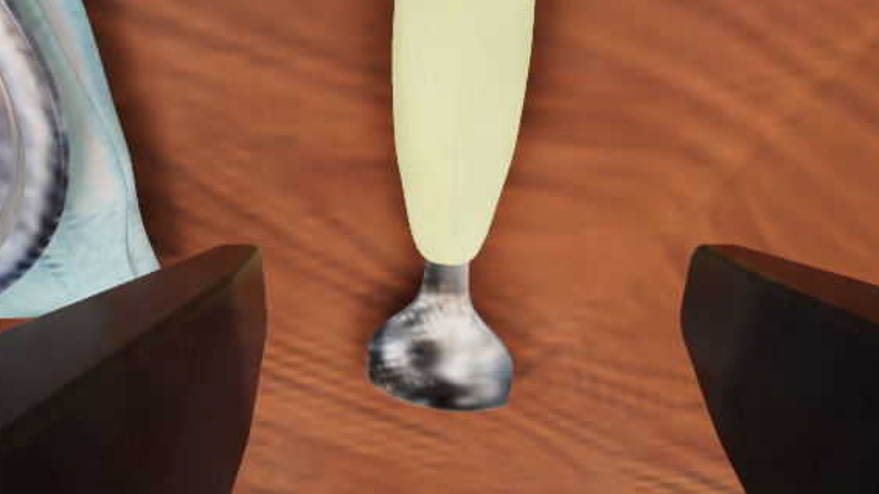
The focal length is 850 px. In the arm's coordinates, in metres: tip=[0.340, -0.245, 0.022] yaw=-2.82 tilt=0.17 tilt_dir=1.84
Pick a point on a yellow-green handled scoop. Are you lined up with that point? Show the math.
Yellow-green handled scoop: at (458, 128)
Spot straight below the gripper: (456, 67)
Offset right in the picture ≈ 0.000 m
Offset up in the picture ≈ -0.012 m
Picture right, in the arm's axes = (cos(yaw), sin(yaw)) = (cos(-2.82), sin(-2.82)) = (-0.949, -0.316)
Picture up, in the arm's axes = (-sin(yaw), cos(yaw)) = (0.316, -0.949)
Move = offset right · picture right + offset up · picture up = 0.000 · (-0.949, -0.316) + (-0.012) · (0.316, -0.949) = (-0.004, 0.011) m
New position = tip + move = (0.340, -0.245) + (-0.004, 0.011) = (0.336, -0.234) m
Length of the move = √((-0.004)² + 0.011²) = 0.012 m
Lined up (within 0.02 m)? 0.012 < 0.02, so yes
